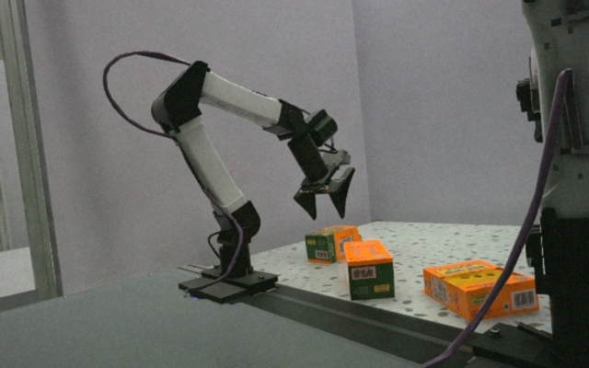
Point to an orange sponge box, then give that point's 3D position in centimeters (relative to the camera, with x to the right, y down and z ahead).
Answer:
(365, 262), at (11.4, 12.6, 64.5)

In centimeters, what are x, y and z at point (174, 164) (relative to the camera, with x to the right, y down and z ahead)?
(-31.8, -5.2, 106.4)

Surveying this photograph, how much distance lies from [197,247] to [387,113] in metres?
0.817

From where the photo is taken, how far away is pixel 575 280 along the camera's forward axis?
0.365 metres

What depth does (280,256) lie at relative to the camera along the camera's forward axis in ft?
3.518

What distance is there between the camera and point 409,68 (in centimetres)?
136.0

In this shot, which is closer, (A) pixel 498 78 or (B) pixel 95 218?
(B) pixel 95 218

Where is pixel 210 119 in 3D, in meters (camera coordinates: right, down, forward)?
(-0.237, -0.183, 1.134)

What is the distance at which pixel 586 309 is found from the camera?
0.335 meters

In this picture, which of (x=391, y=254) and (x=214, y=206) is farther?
(x=391, y=254)

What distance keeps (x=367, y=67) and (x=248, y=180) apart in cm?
65.4

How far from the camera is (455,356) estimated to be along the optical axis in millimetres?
432

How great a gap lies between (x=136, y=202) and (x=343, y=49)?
92.7 cm

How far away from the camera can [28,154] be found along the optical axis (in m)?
0.995

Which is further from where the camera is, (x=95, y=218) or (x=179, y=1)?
(x=179, y=1)

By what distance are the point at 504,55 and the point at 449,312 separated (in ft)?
2.831

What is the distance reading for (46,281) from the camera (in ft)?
3.303

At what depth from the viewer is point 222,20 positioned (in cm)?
116.8
